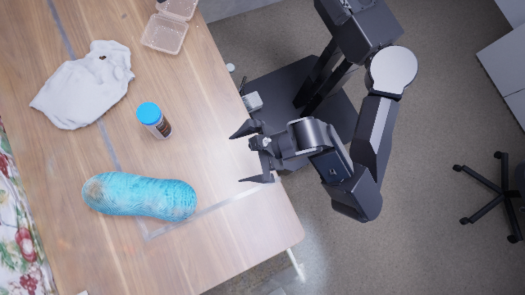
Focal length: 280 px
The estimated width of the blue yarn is 113 mm.
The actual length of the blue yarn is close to 325 mm.
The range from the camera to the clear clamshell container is 1011 mm.
